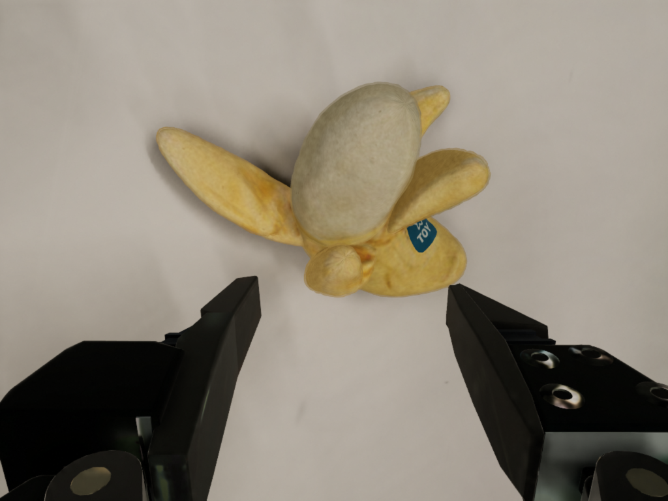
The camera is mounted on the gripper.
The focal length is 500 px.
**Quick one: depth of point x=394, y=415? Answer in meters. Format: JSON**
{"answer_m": 0.278}

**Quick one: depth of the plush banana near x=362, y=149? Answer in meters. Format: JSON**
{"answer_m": 0.148}

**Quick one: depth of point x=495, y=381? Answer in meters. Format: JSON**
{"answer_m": 0.088}

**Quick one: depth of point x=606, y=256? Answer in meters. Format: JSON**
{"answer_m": 0.313}

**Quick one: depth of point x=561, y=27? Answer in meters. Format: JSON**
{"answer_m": 0.246}

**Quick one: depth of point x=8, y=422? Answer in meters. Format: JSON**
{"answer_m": 0.073}

